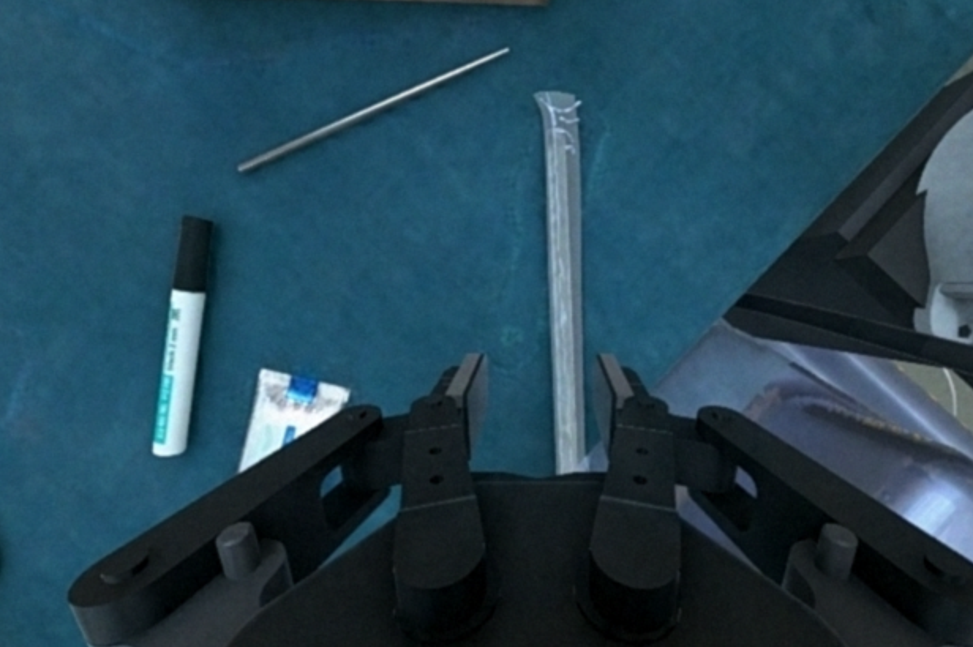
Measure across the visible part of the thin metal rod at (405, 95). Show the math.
Real size ≈ 17.9 cm
Edge pixels: (238, 169), (508, 50)
Apparent size = √((508 - 238)² + (169 - 50)²) = 295 px
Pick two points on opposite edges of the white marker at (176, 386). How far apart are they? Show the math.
Real size ≈ 10.1 cm
Edge pixels: (168, 455), (188, 292)
Apparent size = √((188 - 168)² + (455 - 292)²) = 164 px
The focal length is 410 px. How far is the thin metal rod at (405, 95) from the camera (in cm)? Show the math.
Distance from the camera = focal length × real size / apparent size = 410 × 17.9 / 295 = 24.9 cm
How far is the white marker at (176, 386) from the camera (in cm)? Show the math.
Distance from the camera = focal length × real size / apparent size = 410 × 10.1 / 164 = 25.2 cm
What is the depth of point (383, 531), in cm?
6.9
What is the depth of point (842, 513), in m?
0.07
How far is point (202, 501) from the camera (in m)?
0.07
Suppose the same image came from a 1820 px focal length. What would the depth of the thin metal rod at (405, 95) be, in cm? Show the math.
Distance from the camera = focal length × real size / apparent size = 1820 × 17.9 / 295 = 110.4 cm
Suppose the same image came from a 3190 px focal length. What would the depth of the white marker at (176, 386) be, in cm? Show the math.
Distance from the camera = focal length × real size / apparent size = 3190 × 10.1 / 164 = 196.5 cm
